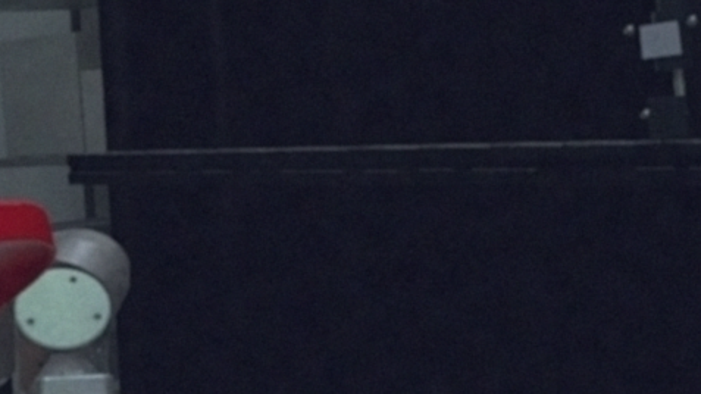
**The surface at (418, 163) and the surface at (438, 25): how much farther off is the second one?**
30 cm.

**What's the range from the camera to the surface at (598, 247)?**
The depth is 214 cm.

**Find the depth of the surface at (459, 121).**
Close to 230 cm.

**How long would a straight line from the surface at (371, 328) to the surface at (576, 119) be?**
About 42 cm.

**Calculate the distance from the surface at (438, 25) to the surface at (351, 319).**
About 40 cm, straight-line.

**Along the viewing direction, how far away is the surface at (371, 328)?**
Its depth is about 240 cm.

**Between the surface at (598, 247) and the surface at (418, 163), what's the distance?**
roughly 27 cm

